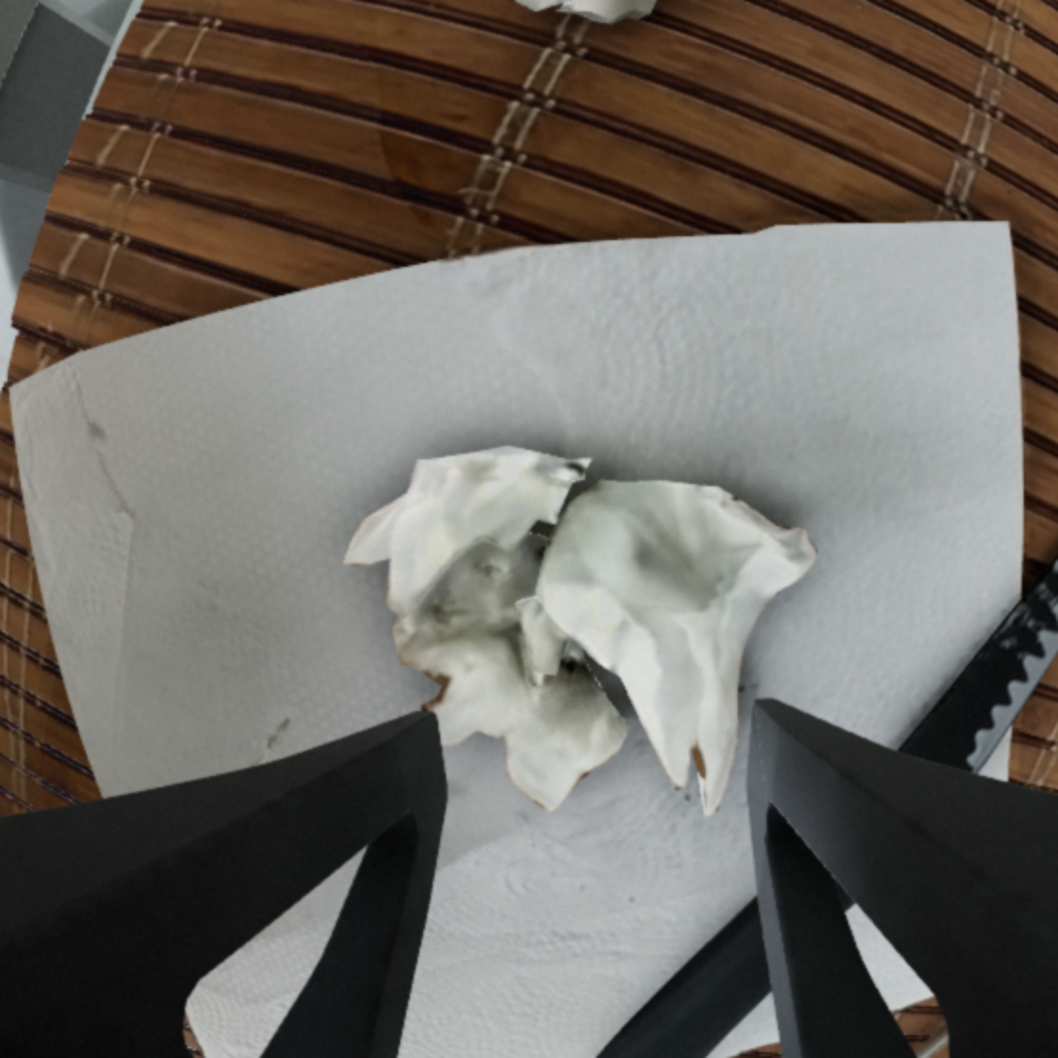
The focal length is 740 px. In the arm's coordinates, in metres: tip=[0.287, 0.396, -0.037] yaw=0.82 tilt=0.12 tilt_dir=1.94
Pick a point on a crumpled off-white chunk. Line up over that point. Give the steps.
Crumpled off-white chunk: at (677, 595)
Going straight down, the gripper lands at: (592, 642)
Error right in the picture: about 0.015 m
Error up in the picture: about 0.012 m
Picture right, in the arm's axes = (cos(yaw), sin(yaw)) = (cos(0.82), sin(0.82)) = (0.682, 0.731)
Picture up, in the arm's axes = (-sin(yaw), cos(yaw)) = (-0.731, 0.682)
Move = error right * picture right + error up * picture up = 0.015 * (0.682, 0.731) + 0.012 * (-0.731, 0.682) = (0.001, 0.019) m
Goal = tip + move = (0.287, 0.396) + (0.001, 0.019) = (0.288, 0.415) m
Distance to move = sqrt(0.001^2 + 0.019^2) = 0.019 m
Already lined up (within 0.02 m)? 0.019 < 0.02, so yes
